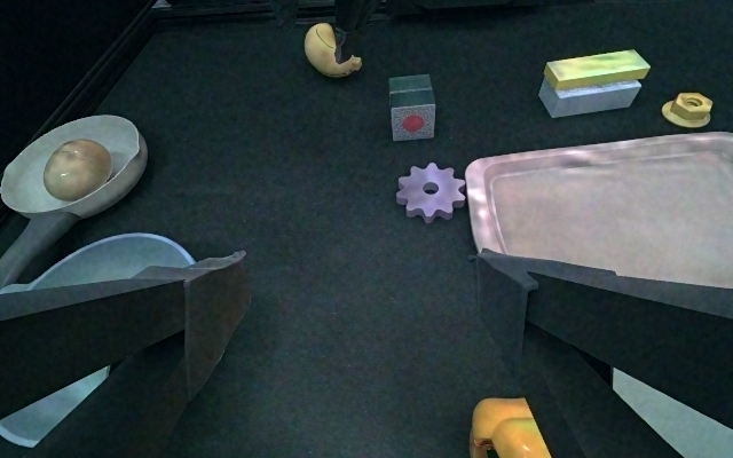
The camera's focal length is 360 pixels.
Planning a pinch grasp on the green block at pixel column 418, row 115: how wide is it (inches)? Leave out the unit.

1.4

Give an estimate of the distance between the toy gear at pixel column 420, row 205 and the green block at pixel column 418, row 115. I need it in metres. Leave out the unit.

0.085

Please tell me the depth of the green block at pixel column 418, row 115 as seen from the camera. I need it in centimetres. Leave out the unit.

30.3

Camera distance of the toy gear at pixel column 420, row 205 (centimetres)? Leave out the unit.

27.3

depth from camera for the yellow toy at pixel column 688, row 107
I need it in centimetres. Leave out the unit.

29.5

